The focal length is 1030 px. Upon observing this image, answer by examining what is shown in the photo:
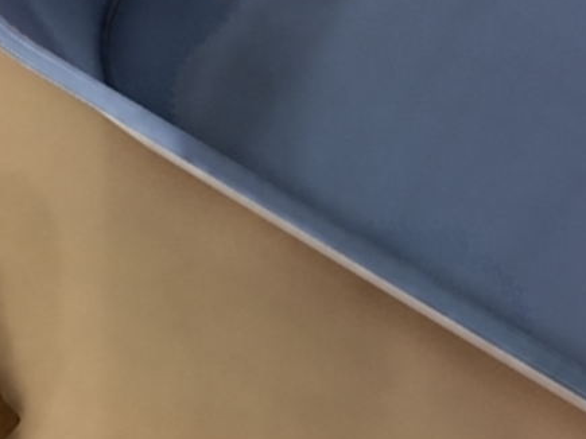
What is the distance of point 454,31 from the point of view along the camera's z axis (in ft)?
0.770

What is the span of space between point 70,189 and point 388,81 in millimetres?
79

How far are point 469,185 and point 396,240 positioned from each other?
20 millimetres

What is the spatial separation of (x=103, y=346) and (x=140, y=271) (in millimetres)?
20

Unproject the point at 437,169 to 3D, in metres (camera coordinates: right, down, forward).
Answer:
(0.032, -0.011, 0.232)

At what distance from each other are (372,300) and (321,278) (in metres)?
0.013

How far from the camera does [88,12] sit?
232 millimetres

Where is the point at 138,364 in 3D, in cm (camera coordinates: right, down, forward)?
(-3.6, 3.4, 23.9)

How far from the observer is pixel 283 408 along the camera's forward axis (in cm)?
23.6

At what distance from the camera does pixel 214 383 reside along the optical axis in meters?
0.237

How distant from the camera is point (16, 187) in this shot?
24.7 centimetres

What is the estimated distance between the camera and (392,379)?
0.235 meters

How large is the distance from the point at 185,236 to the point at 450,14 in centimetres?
7.8

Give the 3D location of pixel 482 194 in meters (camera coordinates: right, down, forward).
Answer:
(0.041, -0.005, 0.230)

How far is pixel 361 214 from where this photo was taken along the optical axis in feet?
0.763

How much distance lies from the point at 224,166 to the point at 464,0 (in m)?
0.107

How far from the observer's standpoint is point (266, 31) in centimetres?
23.8

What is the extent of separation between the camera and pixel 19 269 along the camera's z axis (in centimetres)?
24.4
